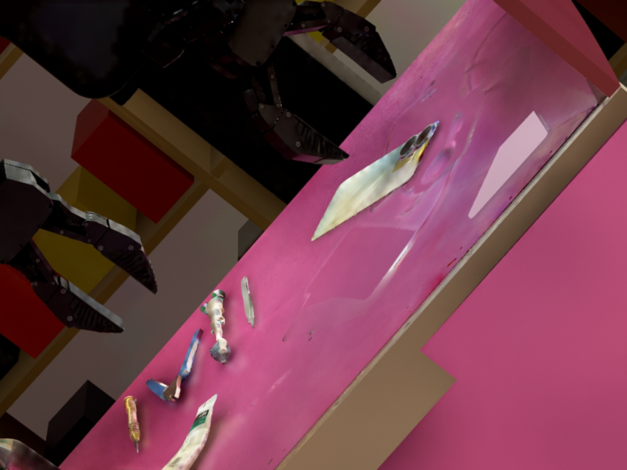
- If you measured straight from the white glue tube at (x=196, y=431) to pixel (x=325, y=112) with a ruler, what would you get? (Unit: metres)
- It's about 0.77 meters.
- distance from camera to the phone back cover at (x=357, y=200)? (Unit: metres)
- 2.57 meters.
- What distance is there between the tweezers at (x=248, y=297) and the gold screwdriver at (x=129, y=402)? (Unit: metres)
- Close to 0.17 meters.
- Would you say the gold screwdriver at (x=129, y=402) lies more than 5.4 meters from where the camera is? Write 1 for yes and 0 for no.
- 0
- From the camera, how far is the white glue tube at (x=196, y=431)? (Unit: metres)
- 2.48 meters or so.
